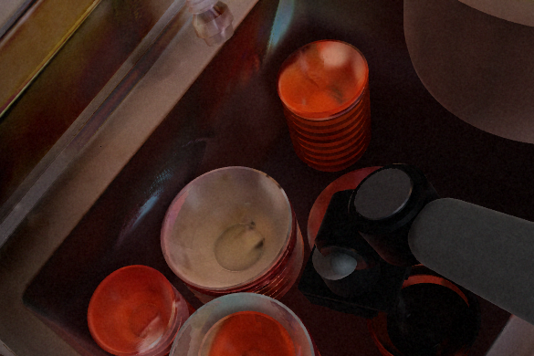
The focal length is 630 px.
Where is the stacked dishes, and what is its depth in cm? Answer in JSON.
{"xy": [222, 250], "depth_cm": 82.3}
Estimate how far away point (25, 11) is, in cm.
64.3
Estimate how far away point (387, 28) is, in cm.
73.1
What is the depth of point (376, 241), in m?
0.477
